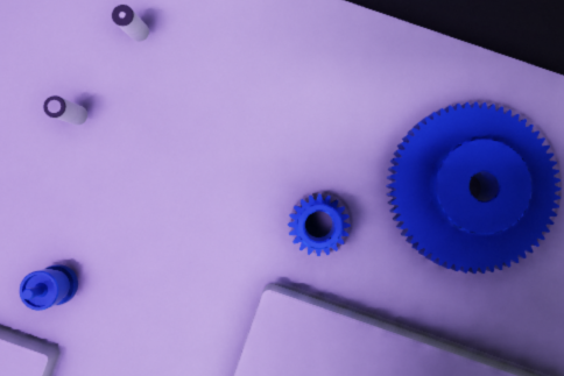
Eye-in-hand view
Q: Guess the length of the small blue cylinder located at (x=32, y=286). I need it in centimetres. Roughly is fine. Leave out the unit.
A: 2
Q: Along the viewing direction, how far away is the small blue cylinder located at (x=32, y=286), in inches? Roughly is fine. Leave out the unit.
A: 7
